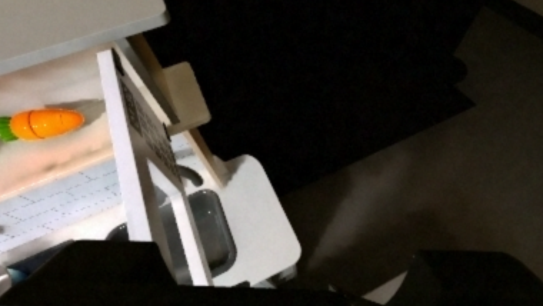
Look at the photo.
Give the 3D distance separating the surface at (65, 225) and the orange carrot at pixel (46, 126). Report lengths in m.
Roughly 0.346 metres.

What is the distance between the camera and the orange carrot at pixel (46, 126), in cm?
Roughly 32.0 centimetres.

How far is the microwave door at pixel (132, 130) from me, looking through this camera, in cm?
Roughly 18.9 centimetres.

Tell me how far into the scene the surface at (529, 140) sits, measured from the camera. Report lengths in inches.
Roughly 45.0 inches.

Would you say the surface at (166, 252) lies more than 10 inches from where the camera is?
No.

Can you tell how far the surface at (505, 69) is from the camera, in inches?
Roughly 54.2 inches.

